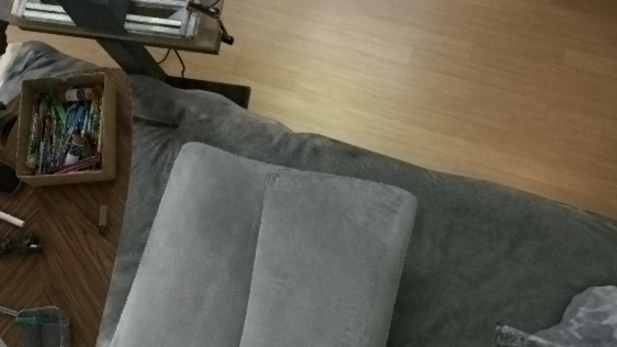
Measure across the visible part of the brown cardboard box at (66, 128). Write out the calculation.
Physical span ≈ 24.3 cm
Edge pixels: (66, 76), (66, 183)
Apparent span = 183 − 76 = 107 px
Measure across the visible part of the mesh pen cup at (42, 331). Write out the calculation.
Physical span ≈ 11.8 cm
Edge pixels: (16, 334), (70, 328)
Apparent span = √((70 − 16)² + (334 − 328)²) = 54 px
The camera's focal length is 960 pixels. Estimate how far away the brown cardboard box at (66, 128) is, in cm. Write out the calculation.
Depth = focal length × physical span ÷ apparent span = 960 × 24.3 ÷ 107 = 218.0 cm
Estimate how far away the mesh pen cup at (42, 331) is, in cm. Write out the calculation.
Depth = focal length × physical span ÷ apparent span = 960 × 11.8 ÷ 54 = 209.8 cm
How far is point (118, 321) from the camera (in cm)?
257.8
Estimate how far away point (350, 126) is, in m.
3.107
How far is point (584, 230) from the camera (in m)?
2.457
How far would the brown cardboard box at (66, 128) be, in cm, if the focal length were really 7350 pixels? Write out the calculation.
Depth = focal length × physical span ÷ apparent span = 7350 × 24.3 ÷ 107 = 1669.2 cm
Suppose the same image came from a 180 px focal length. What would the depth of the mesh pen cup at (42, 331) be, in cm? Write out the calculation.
Depth = focal length × physical span ÷ apparent span = 180 × 11.8 ÷ 54 = 39.3 cm
